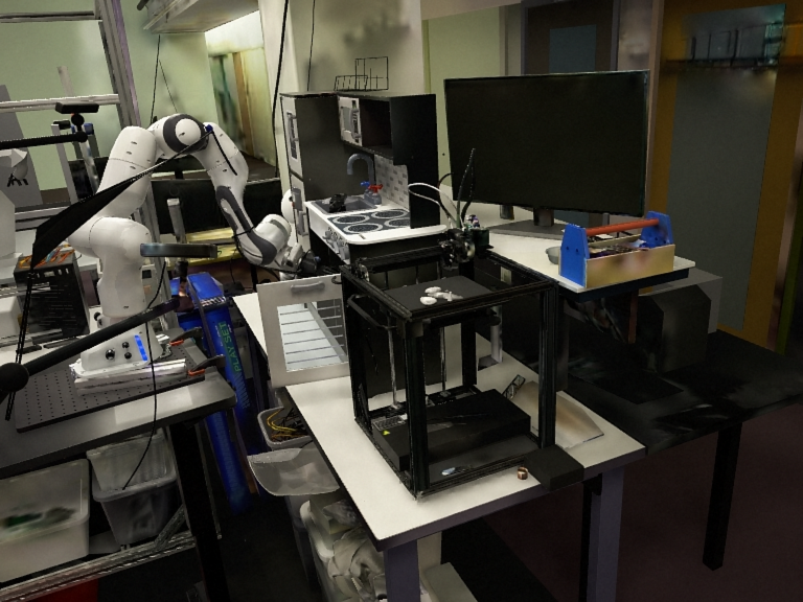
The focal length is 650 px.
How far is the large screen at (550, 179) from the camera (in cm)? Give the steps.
Physical span ≈ 45.8 cm
Edges: (546, 74), (553, 239)
Apparent span = √((553 - 546)² + (239 - 74)²) = 165 px
Distance = focal length · physical span / apparent span = 650 · 45.8 / 165 = 180.4 cm
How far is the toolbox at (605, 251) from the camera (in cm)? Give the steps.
Physical span ≈ 26.8 cm
Edges: (558, 259), (673, 241)
Apparent span = √((673 - 558)² + (259 - 241)²) = 116 px
Distance = focal length · physical span / apparent span = 650 · 26.8 / 116 = 150.2 cm
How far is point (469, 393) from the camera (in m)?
1.997
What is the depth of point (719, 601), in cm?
229.9
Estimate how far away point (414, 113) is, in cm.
179.3
